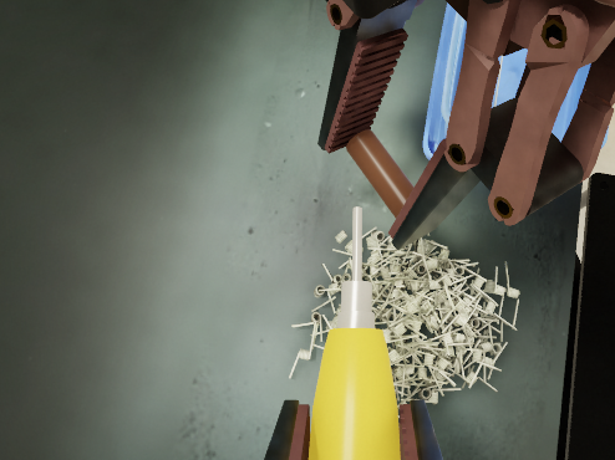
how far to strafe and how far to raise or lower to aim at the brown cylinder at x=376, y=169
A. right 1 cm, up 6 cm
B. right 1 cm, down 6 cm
A.

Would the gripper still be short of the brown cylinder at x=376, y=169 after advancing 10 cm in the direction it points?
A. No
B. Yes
A.

